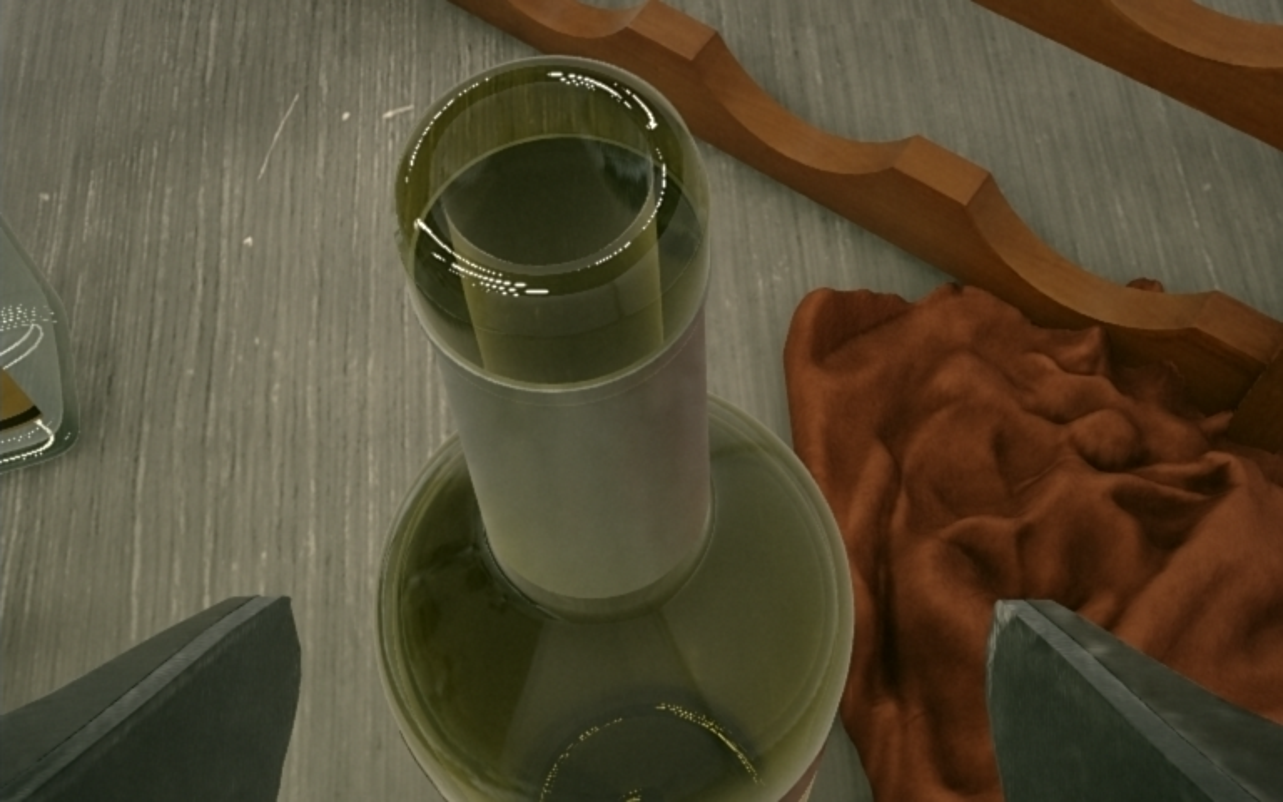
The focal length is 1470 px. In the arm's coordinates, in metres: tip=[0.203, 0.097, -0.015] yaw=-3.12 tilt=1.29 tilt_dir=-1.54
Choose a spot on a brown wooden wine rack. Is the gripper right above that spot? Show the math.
Brown wooden wine rack: at (949, 196)
Spot straight below the gripper: (660, 734)
Error right in the image ≈ 0.078 m
Error up in the image ≈ 0.196 m
Image right, in the arm's axes = (cos(yaw), sin(yaw)) = (cos(-3.12), sin(-3.12)) = (-1.000, -0.022)
Image up, in the arm's axes = (-sin(yaw), cos(yaw)) = (0.022, -1.000)
Move = error right · image right + error up · image up = 0.078 · (-1.000, -0.022) + 0.196 · (0.022, -1.000) = (-0.074, -0.198) m
Goal = tip + move = (0.203, 0.097) + (-0.074, -0.198) = (0.129, -0.101) m
Length of the move = √((-0.074)² + (-0.198)²) = 0.211 m
Lined up (within 0.02 m)? 0.211 ≥ 0.02, so no
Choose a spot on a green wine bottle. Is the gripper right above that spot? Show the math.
Green wine bottle: at (567, 609)
Spot straight below the gripper: (660, 734)
Error right in the image ≈ -0.012 m
Error up in the image ≈ 0.012 m
Image right, in the arm's axes = (cos(yaw), sin(yaw)) = (cos(-3.12), sin(-3.12)) = (-1.000, -0.022)
Image up, in the arm's axes = (-sin(yaw), cos(yaw)) = (0.022, -1.000)
Move = error right · image right + error up · image up = -0.012 · (-1.000, -0.022) + 0.012 · (0.022, -1.000) = (0.012, -0.012) m
Goal = tip + move = (0.203, 0.097) + (0.012, -0.012) = (0.215, 0.085) m
Length of the move = √(0.012² + (-0.012)²) = 0.017 m
Lined up (within 0.02 m)? 0.017 < 0.02, so yes
